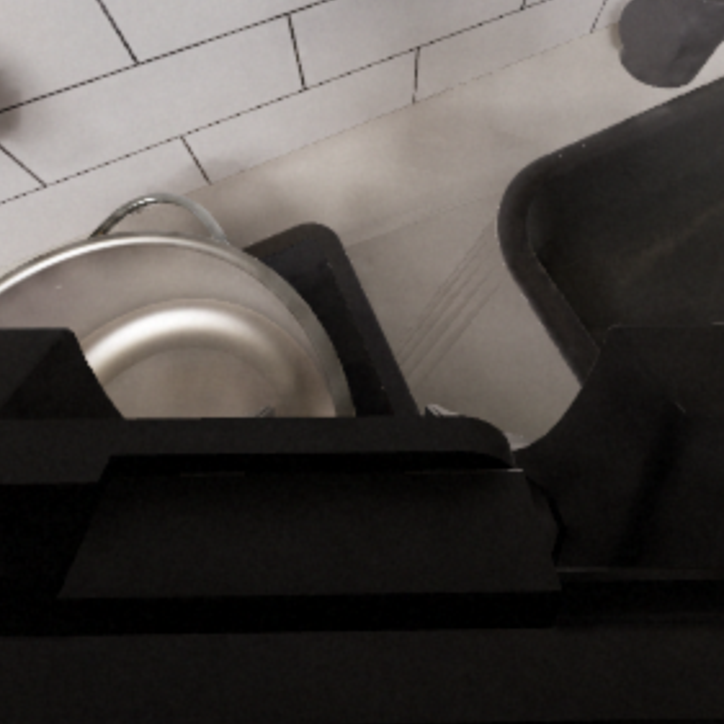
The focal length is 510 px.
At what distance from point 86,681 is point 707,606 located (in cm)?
3.8

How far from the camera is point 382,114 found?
20.2cm

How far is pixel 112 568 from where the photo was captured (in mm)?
37

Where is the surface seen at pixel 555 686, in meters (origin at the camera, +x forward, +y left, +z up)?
(0.032, -0.009, -0.013)

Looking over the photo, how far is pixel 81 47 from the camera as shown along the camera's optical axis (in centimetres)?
11.8

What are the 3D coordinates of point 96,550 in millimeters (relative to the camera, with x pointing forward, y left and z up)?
(37, 16, -9)

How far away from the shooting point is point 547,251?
0.805 ft

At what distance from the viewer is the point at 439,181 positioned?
0.647 ft

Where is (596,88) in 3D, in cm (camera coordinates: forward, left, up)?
(20.0, -10.8, 12.7)

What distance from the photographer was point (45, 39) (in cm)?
11.2

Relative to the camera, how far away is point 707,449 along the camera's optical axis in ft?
0.158

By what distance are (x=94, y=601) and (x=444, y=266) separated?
17.2 cm

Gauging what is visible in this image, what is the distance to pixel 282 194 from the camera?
0.656ft

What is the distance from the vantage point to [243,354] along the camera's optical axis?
0.605 feet
